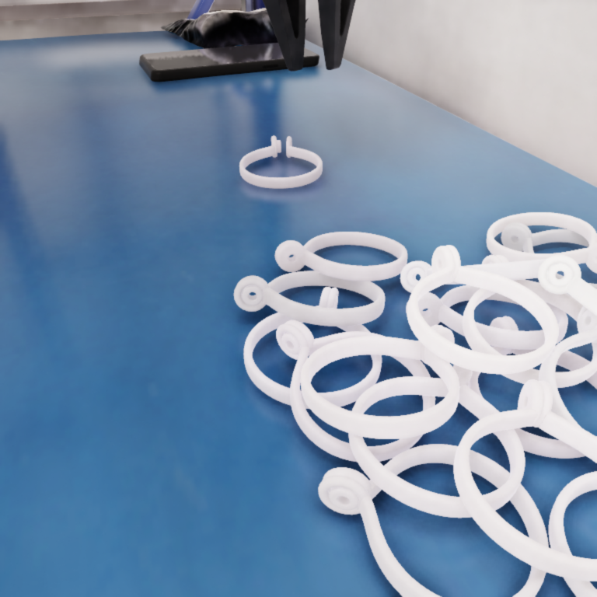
Input: If I'm looking through this camera, how far away is the spot at (93, 109) (cm)? Format: JSON
Output: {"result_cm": 43.2}
Input: Camera-wise, the spot at (396, 106) or the closed white ring @ (442, 270), which is closer? Format: JSON
Output: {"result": "closed white ring @ (442, 270)"}
Input: What distance is the spot at (278, 487) from the camera at (cm)? Format: JSON
Output: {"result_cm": 14.9}
Input: Give me the range from the camera to the white plastic ring @ (319, 316). (Unit: cm) Format: JSON
Output: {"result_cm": 18.6}
